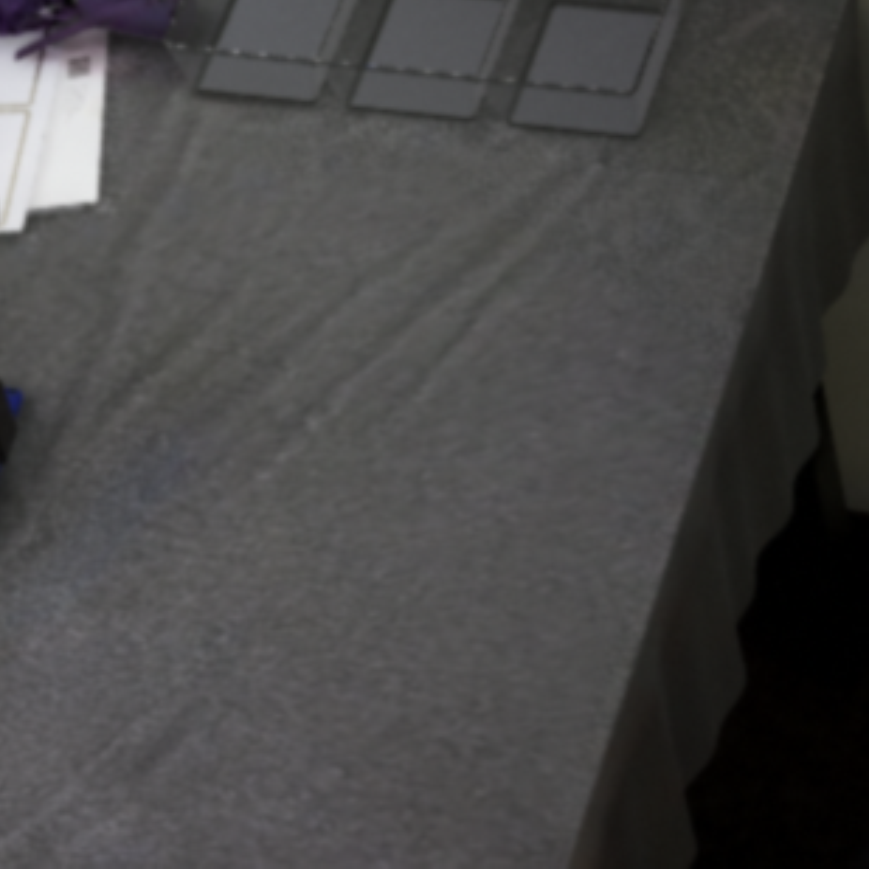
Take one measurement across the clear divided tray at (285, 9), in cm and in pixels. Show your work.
True span ~ 34.0 cm
Edge pixels: (180, 2), (671, 46)
Span in pixels = sqrt((671 - 180)**2 + (46 - 2)**2) = 493 px
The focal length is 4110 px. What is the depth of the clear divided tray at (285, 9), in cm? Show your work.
Distance = focal length * true span / span in pixels = 4110 * 34.0 / 493 = 283.4 cm
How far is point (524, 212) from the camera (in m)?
2.633
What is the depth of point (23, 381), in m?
2.650
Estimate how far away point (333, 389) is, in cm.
257.9
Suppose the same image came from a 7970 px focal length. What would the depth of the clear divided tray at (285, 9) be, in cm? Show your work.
Distance = focal length * true span / span in pixels = 7970 * 34.0 / 493 = 549.7 cm
